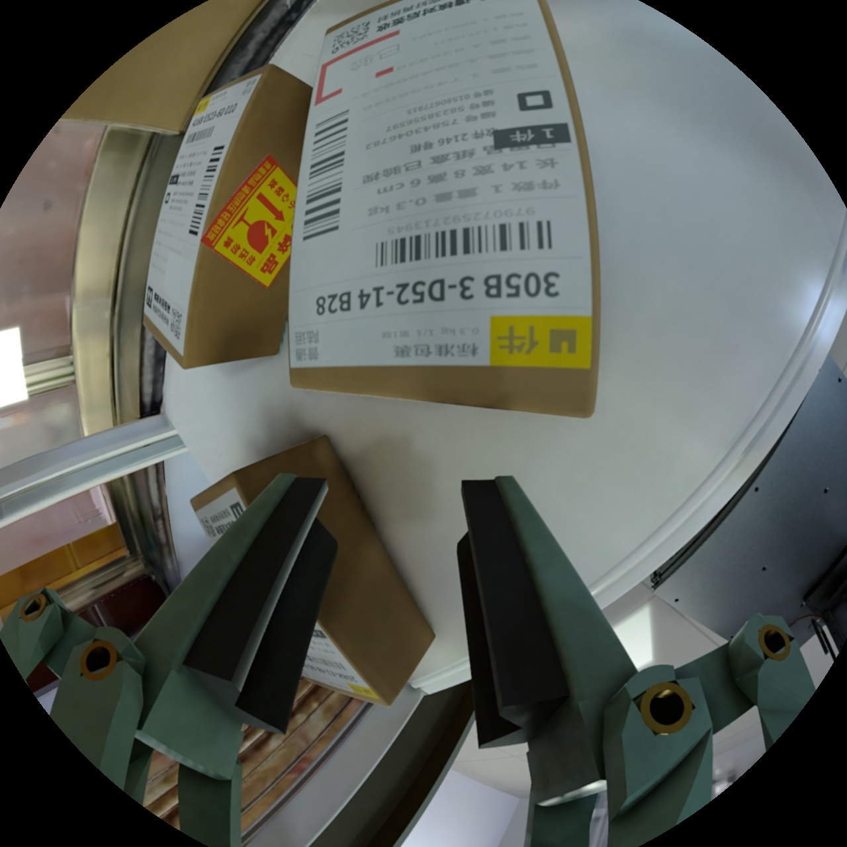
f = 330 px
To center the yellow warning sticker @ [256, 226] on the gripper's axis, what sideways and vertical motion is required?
Left by 69 mm; up by 90 mm.

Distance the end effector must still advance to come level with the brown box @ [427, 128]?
Approximately 14 mm.

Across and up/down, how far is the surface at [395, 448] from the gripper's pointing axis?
Left by 7 mm; down by 19 mm.

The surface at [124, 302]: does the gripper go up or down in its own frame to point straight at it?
Up.

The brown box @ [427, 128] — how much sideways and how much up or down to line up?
Right by 8 mm; up by 93 mm.

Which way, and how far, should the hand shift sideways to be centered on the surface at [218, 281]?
Left by 85 mm.

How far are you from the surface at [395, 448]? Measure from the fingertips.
Approximately 86 mm.

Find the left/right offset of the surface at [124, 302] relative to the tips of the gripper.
Left by 332 mm.

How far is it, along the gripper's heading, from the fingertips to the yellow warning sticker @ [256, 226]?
Approximately 79 mm.

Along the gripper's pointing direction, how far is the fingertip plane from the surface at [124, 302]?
Approximately 214 mm.

